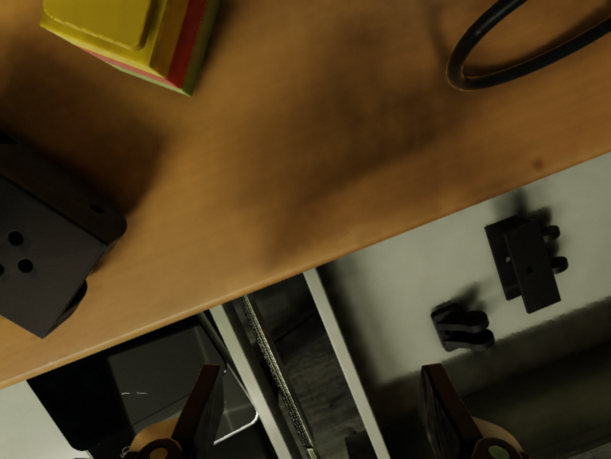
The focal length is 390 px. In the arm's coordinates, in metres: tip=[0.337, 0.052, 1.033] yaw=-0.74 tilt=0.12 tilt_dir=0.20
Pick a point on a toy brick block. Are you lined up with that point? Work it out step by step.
Toy brick block: at (195, 60)
Going straight down, the gripper lands at: (283, 188)
Offset right in the picture ≈ -0.048 m
Offset up in the picture ≈ 0.124 m
Picture right, in the arm's axes = (cos(yaw), sin(yaw)) = (cos(-0.74), sin(-0.74)) = (0.738, -0.674)
Picture up, in the arm's axes = (-sin(yaw), cos(yaw)) = (0.674, 0.738)
Move = offset right × picture right + offset up × picture up = -0.048 × (0.738, -0.674) + 0.124 × (0.674, 0.738) = (0.048, 0.124) m
Target = tip + move = (0.337, 0.052) + (0.048, 0.124) = (0.385, 0.176) m
Length of the move = √(0.048² + 0.124²) = 0.133 m
Lined up (within 0.02 m)? 0.133 ≥ 0.02, so no
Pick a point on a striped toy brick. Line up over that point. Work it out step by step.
Striped toy brick: at (188, 38)
Going straight down, the gripper lands at: (283, 188)
Offset right in the picture ≈ -0.047 m
Offset up in the picture ≈ 0.127 m
Picture right, in the arm's axes = (cos(yaw), sin(yaw)) = (cos(-0.74), sin(-0.74)) = (0.738, -0.674)
Picture up, in the arm's axes = (-sin(yaw), cos(yaw)) = (0.674, 0.738)
Move = offset right × picture right + offset up × picture up = -0.047 × (0.738, -0.674) + 0.127 × (0.674, 0.738) = (0.051, 0.125) m
Target = tip + move = (0.337, 0.052) + (0.051, 0.125) = (0.388, 0.177) m
Length of the move = √(0.051² + 0.125²) = 0.135 m
Already lined up (within 0.02 m)? 0.135 ≥ 0.02, so no
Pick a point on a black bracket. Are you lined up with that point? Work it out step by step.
Black bracket: at (526, 248)
Going straight down, the gripper lands at: (283, 188)
Offset right in the picture ≈ 0.191 m
Offset up in the picture ≈ 0.010 m (measured parallel to the ground, though from here the point appears below the landing spot)
Picture right, in the arm's axes = (cos(yaw), sin(yaw)) = (cos(-0.74), sin(-0.74)) = (0.738, -0.674)
Picture up, in the arm's axes = (-sin(yaw), cos(yaw)) = (0.674, 0.738)
Move = offset right × picture right + offset up × picture up = 0.191 × (0.738, -0.674) + 0.010 × (0.674, 0.738) = (0.148, -0.121) m
Target = tip + move = (0.337, 0.052) + (0.148, -0.121) = (0.485, -0.069) m
Length of the move = √(0.148² + (-0.121)²) = 0.191 m
Lined up (within 0.02 m)? 0.191 ≥ 0.02, so no
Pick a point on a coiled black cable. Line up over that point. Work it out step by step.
Coiled black cable: at (465, 45)
Going straight down, the gripper lands at: (283, 188)
Offset right in the picture ≈ 0.051 m
Offset up in the picture ≈ 0.124 m
Picture right, in the arm's axes = (cos(yaw), sin(yaw)) = (cos(-0.74), sin(-0.74)) = (0.738, -0.674)
Picture up, in the arm's axes = (-sin(yaw), cos(yaw)) = (0.674, 0.738)
Move = offset right × picture right + offset up × picture up = 0.051 × (0.738, -0.674) + 0.124 × (0.674, 0.738) = (0.121, 0.057) m
Target = tip + move = (0.337, 0.052) + (0.121, 0.057) = (0.458, 0.109) m
Length of the move = √(0.121² + 0.057²) = 0.134 m
Already lined up (within 0.02 m)? 0.134 ≥ 0.02, so no
